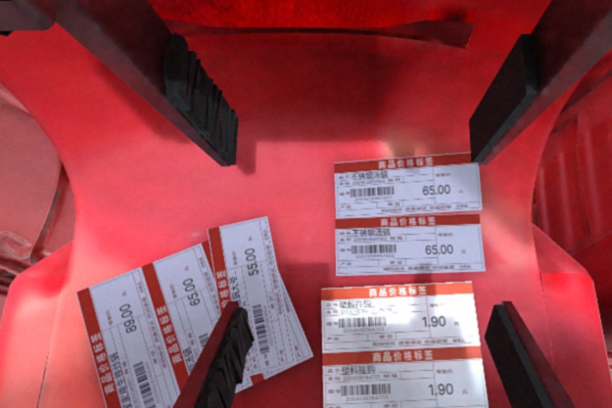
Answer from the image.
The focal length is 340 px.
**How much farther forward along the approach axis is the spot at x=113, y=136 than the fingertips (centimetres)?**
11.8 centimetres.

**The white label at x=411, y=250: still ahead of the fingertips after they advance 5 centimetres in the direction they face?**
Yes.

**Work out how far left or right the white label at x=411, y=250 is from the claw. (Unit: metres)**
0.030 metres to the right.

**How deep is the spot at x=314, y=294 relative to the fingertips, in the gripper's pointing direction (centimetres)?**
6.4 centimetres.

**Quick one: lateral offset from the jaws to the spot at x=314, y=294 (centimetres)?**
3.1 centimetres to the left.

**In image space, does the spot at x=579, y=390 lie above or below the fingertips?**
Below.

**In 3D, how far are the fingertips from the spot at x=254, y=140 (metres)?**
0.158 metres.

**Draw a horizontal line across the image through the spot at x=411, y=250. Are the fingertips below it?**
Yes.

